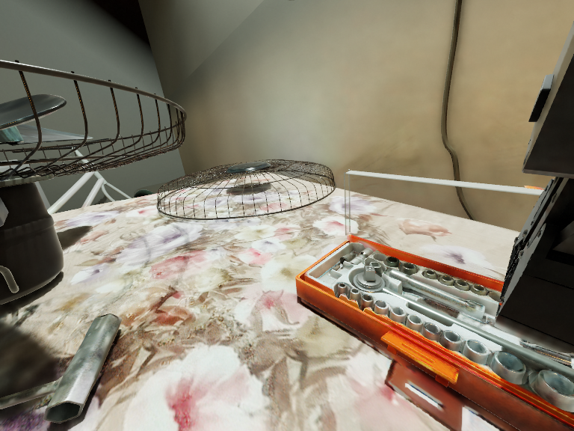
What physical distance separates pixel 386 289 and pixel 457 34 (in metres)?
0.443

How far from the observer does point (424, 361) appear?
0.143 metres

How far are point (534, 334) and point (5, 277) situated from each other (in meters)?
0.410

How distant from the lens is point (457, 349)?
0.509 feet

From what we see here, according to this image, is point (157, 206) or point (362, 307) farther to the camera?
point (157, 206)

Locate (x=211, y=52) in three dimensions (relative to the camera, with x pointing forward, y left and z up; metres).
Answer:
(1.248, 0.413, 0.884)

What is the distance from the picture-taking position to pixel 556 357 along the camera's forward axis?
0.155 meters

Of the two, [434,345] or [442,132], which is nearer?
[434,345]

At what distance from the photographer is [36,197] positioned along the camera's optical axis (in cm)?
29.0

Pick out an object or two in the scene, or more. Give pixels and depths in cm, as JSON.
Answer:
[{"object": "black pedestal fan", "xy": [32, 270], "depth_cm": 27.5}]

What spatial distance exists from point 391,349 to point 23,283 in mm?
399

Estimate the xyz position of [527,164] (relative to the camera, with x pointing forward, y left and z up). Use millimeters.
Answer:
(67, -71, 15)

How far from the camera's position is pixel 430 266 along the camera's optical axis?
23.8 cm

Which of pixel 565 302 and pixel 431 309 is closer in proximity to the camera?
pixel 565 302

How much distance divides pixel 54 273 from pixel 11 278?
7.7cm

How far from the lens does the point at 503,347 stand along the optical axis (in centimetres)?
15.2

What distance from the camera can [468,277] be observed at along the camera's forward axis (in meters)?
0.215

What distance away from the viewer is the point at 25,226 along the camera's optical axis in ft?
0.881
